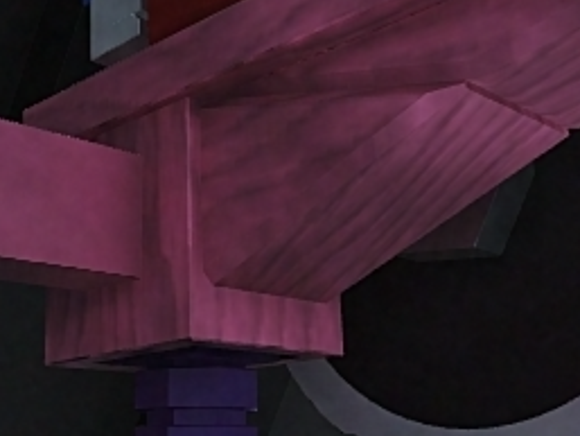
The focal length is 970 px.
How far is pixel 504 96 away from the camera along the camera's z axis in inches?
3.97

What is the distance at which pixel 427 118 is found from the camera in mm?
99

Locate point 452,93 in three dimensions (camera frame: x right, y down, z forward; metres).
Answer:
(0.016, -0.012, 0.097)

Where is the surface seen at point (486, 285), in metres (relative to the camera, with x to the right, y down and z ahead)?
(0.027, 0.009, 0.138)

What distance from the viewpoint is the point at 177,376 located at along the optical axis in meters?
0.123

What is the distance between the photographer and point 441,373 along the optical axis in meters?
0.140

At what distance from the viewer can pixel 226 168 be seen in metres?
0.116

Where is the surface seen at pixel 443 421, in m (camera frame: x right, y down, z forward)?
(0.022, 0.029, 0.139)

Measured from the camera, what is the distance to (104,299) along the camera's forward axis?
0.124 metres

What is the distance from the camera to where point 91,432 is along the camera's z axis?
244mm

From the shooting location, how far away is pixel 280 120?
0.363ft

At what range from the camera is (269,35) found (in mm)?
108
